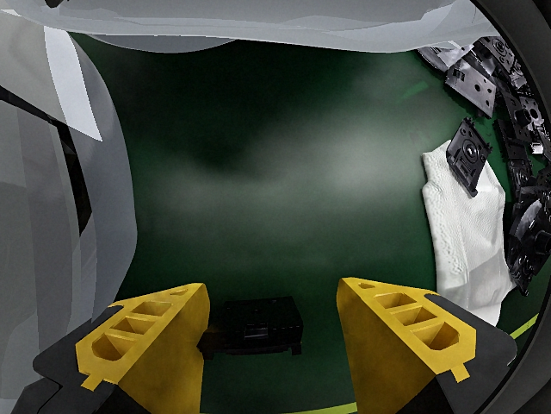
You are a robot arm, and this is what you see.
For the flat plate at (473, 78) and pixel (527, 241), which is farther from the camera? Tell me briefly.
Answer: It's the flat plate at (473, 78).
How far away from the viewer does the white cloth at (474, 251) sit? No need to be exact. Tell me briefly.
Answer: 0.12 metres or so.
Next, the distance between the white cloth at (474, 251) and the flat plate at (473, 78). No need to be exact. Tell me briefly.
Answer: About 0.14 metres apart.
